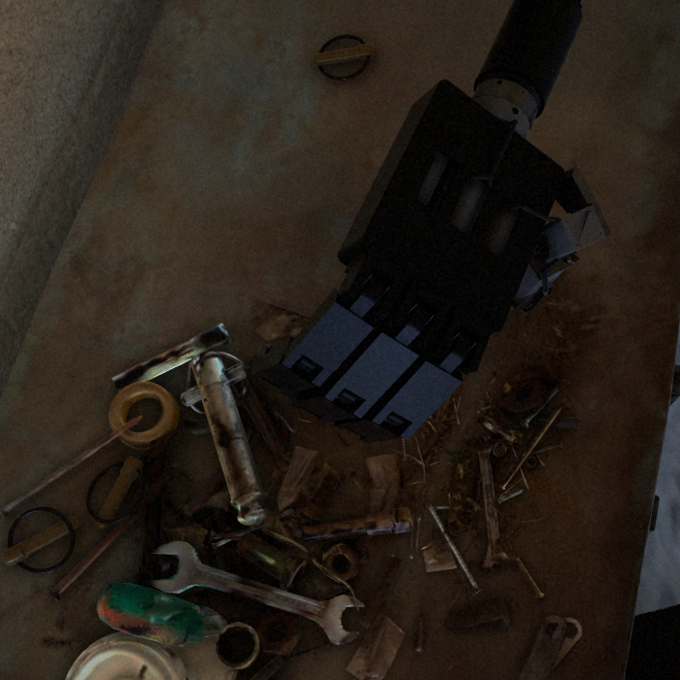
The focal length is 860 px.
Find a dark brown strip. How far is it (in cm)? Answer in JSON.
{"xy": [270, 430], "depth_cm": 65.4}
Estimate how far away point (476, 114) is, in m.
0.55
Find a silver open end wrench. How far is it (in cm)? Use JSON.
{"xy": [324, 618], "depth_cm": 60.9}
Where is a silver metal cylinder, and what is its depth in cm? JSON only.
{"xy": [251, 505], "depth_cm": 62.3}
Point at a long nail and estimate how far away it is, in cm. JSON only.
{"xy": [56, 592], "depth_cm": 62.1}
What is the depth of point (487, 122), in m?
0.56
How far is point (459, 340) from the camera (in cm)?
51.9
